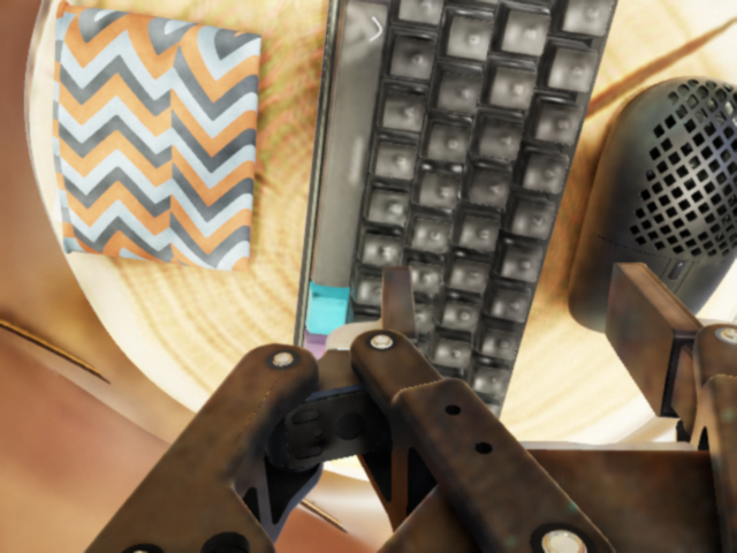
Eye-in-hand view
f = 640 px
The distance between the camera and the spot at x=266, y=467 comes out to 124 mm.
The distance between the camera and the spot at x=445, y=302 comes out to 271 mm.
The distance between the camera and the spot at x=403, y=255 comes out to 270 mm.
